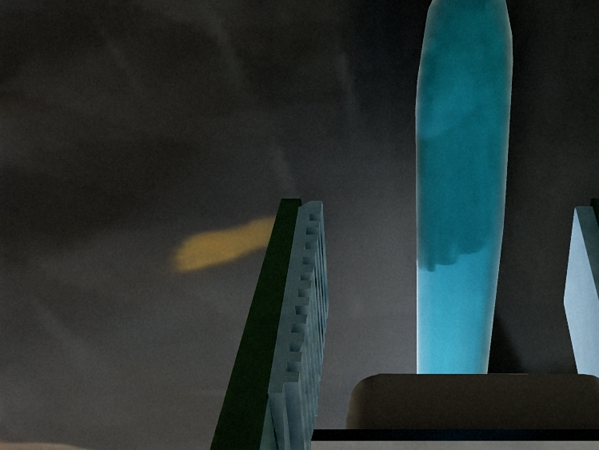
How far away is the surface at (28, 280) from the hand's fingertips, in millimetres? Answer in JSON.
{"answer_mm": 111}

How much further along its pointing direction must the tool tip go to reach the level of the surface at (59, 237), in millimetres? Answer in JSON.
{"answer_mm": 34}

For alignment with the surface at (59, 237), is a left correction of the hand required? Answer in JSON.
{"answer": true}

